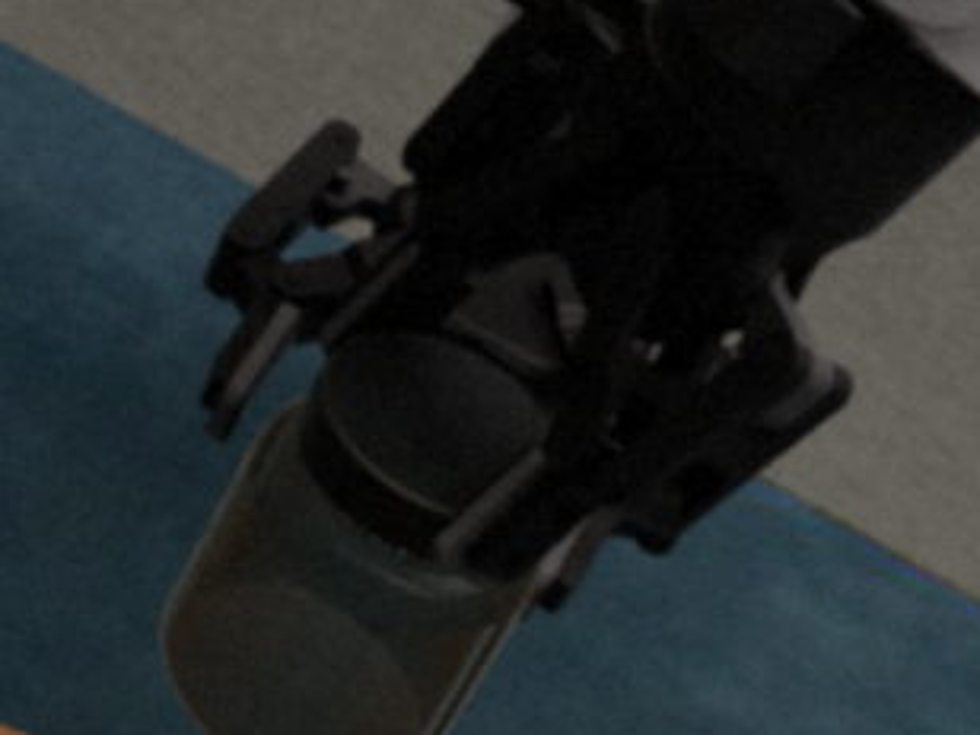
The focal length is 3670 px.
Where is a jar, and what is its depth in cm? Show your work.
Location: (377, 660)
Opposite edges: (206, 534), (467, 697)
Apparent span = √((467 - 206)² + (697 - 534)²) = 308 px
Actual span ≈ 7.7 cm
Distance = focal length × actual span / apparent span = 3670 × 7.7 / 308 = 91.8 cm
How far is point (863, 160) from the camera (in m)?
0.83
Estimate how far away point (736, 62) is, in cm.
77.5
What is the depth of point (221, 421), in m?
0.97
